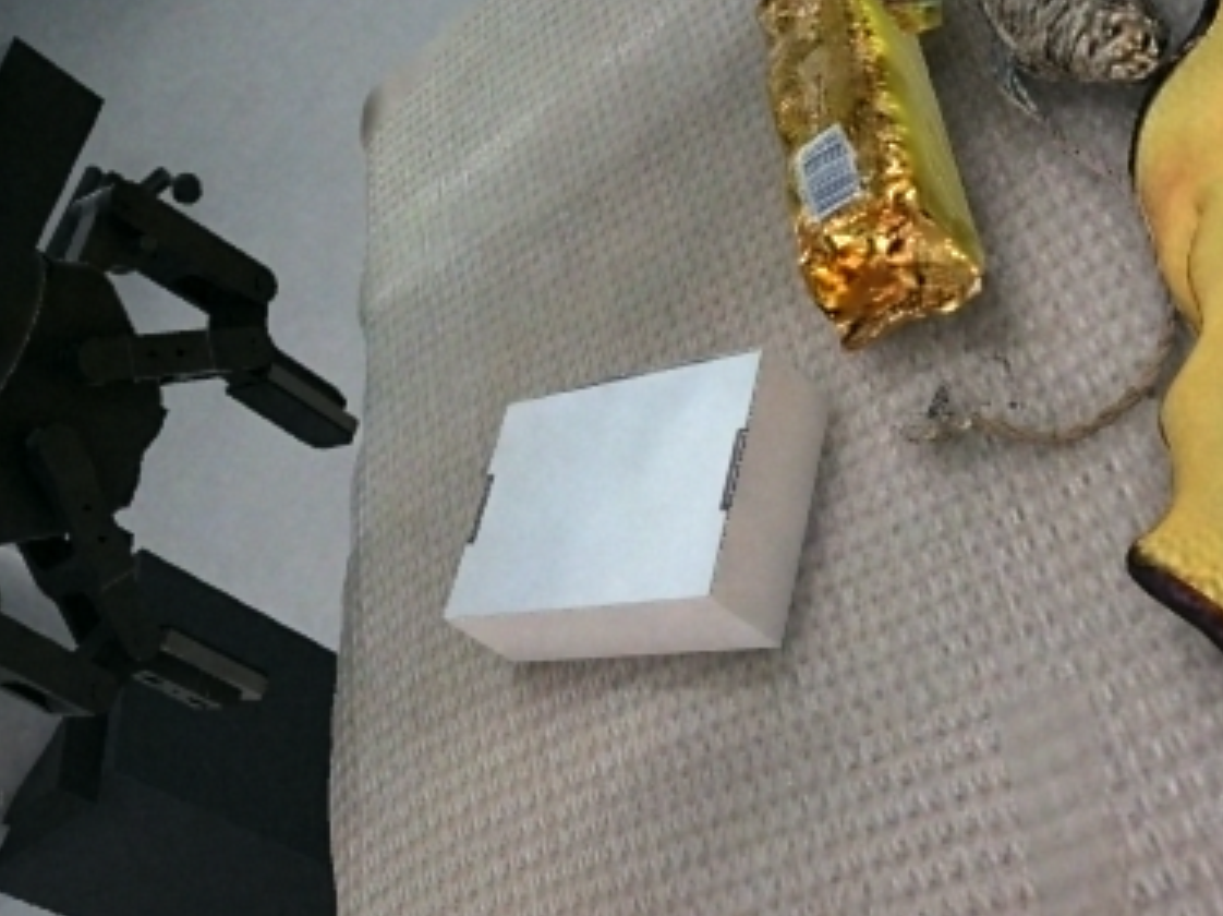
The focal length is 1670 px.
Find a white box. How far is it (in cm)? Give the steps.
Position in the image: (694, 469)
Edges: (629, 373), (645, 654)
Span in pixels = sqrt((645 - 629)**2 + (654 - 373)**2) = 281 px
Physical span ~ 10.3 cm
Depth = focal length * physical span / span in pixels = 1670 * 10.3 / 281 = 61.2 cm
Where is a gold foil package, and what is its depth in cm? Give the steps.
Position in the image: (842, 175)
Edges: (785, 152), (944, 127)
Span in pixels = sqrt((944 - 785)**2 + (152 - 127)**2) = 161 px
Physical span ~ 5.7 cm
Depth = focal length * physical span / span in pixels = 1670 * 5.7 / 161 = 59.1 cm
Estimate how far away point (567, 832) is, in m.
0.58
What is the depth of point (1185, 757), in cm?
43.5
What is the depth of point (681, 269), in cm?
69.5
